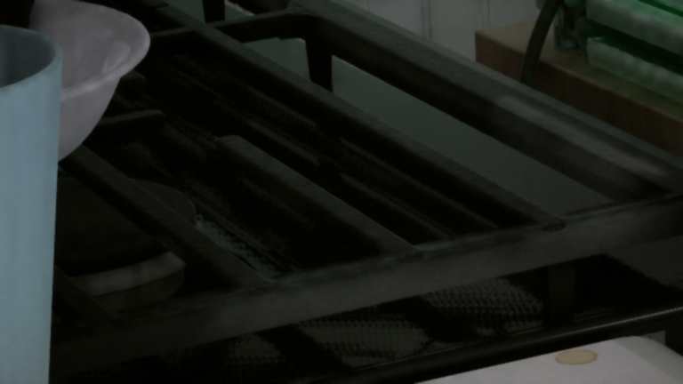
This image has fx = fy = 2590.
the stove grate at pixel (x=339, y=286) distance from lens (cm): 78
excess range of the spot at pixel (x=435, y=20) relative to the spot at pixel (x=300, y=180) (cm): 85
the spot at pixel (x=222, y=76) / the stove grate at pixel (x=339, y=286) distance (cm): 37
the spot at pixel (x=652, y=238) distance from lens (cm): 83
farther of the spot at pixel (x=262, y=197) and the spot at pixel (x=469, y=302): spot at pixel (x=262, y=197)
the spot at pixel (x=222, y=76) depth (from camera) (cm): 114
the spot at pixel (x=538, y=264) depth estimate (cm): 82
